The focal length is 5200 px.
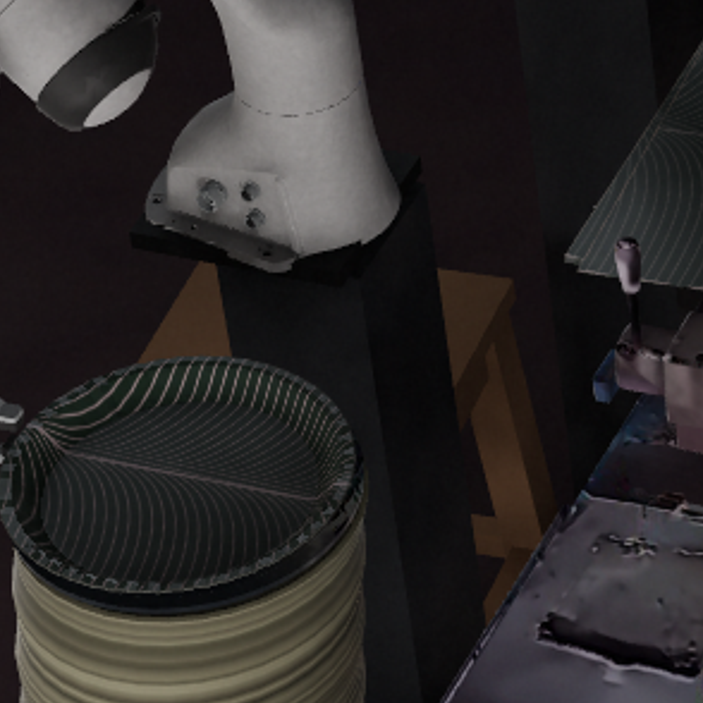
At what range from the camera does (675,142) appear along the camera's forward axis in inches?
180.61

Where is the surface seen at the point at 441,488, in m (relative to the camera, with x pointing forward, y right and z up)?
(4.717, 0.081, -0.125)

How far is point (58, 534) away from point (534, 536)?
3.782ft

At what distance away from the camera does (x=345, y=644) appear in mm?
4265

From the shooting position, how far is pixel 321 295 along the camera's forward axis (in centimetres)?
449.2

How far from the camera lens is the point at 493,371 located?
16.840 feet

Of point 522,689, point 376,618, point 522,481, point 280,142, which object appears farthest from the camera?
point 522,481

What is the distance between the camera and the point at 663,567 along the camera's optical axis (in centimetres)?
416.8

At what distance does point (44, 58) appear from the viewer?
4018 mm

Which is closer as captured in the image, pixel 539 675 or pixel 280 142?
pixel 539 675

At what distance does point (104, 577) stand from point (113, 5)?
1.503 ft

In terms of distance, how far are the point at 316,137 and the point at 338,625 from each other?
0.443 meters

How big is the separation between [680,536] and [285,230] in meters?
0.489

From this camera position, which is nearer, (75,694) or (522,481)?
(75,694)

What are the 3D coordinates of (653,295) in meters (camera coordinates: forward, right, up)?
(5.201, 0.302, 0.056)

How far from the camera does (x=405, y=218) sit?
4529mm

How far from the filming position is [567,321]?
5276 millimetres
